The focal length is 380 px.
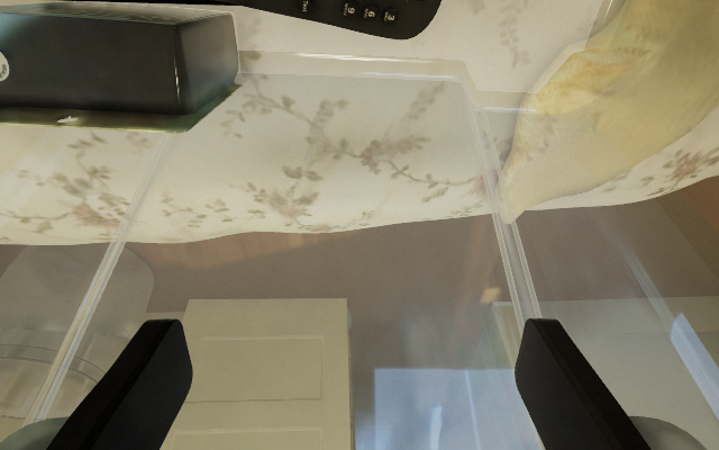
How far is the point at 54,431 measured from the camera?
0.068 metres

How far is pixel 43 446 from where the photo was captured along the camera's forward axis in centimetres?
6.6

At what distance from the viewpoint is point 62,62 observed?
0.547 ft

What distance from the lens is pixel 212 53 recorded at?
0.662 feet

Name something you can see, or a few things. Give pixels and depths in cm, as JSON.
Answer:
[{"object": "cream cloth", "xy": [589, 72], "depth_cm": 23.1}]

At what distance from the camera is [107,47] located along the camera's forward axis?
16.4 centimetres

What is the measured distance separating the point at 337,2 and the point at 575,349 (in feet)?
0.595

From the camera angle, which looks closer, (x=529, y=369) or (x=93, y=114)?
(x=529, y=369)

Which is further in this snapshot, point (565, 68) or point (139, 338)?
point (565, 68)

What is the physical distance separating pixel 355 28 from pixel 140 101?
0.111 m

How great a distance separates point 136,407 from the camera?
0.076 metres

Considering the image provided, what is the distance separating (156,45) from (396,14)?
11.4cm

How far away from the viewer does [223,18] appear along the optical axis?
21.4 centimetres

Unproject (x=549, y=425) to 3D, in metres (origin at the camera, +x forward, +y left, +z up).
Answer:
(0.083, -0.041, -0.043)

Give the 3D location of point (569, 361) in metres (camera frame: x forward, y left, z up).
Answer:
(0.080, -0.044, -0.028)

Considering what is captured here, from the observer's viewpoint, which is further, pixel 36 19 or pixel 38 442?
pixel 36 19

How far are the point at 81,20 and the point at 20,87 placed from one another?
0.145 feet

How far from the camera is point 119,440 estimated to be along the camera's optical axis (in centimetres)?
7.1
